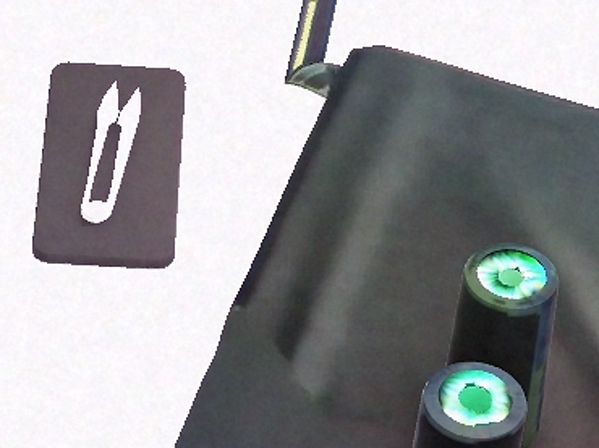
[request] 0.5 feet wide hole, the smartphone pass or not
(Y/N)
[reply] Y
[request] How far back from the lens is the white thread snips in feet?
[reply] 5.9
